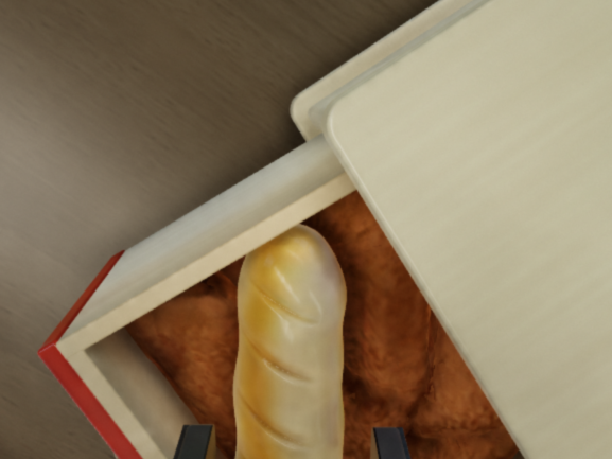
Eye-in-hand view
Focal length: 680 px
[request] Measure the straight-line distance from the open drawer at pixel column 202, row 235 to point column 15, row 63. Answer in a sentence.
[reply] I'd say 10.6 cm.
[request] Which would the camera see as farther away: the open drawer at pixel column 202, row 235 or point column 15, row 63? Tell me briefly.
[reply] Point column 15, row 63.
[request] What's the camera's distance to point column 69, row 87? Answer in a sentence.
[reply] It's 25.0 cm away.
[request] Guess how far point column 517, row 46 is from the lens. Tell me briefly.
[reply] Maybe 15.6 cm.
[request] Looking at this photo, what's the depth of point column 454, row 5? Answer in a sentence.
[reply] Point column 454, row 5 sits about 25.2 cm away.
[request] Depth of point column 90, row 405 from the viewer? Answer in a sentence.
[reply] Its depth is about 18.4 cm.
